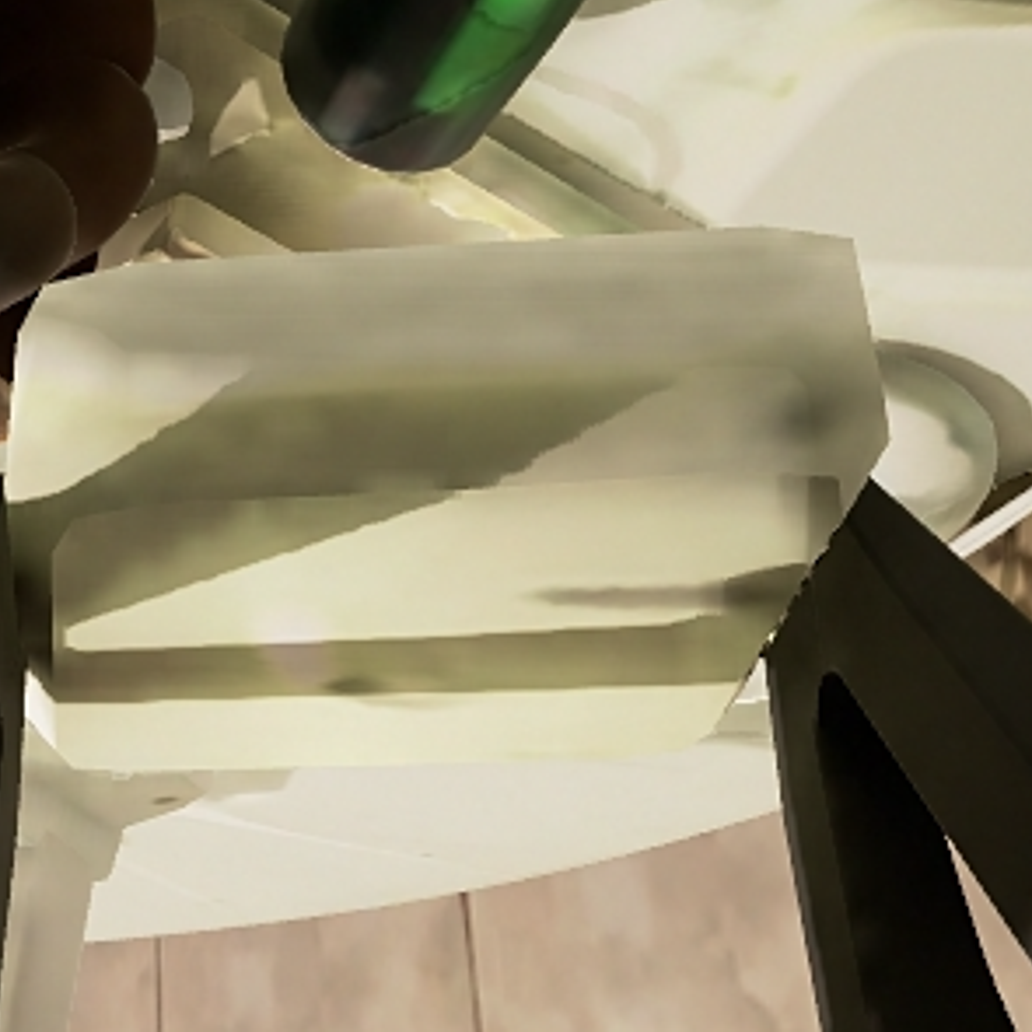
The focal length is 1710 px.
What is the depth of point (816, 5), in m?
0.236
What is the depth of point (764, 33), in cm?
24.0
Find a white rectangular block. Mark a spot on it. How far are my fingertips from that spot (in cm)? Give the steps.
Where the fingertips would meet: at (394, 520), depth ≈ 12.0 cm
White rectangular block: at (533, 536), depth ≈ 9.8 cm
Forward = object depth - fingertip depth = 9.8 - 12.0 = -2.2 cm
Right of the fingertips ≈ 0.6 cm
Down from the fingertips ≈ -0.1 cm
Distance = sqrt(forward^2 + right^2 + down^2) = sqrt((-2.2)^2 + 0.6^2 + (-0.1)^2) = 2.3 cm
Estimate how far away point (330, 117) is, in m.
0.214
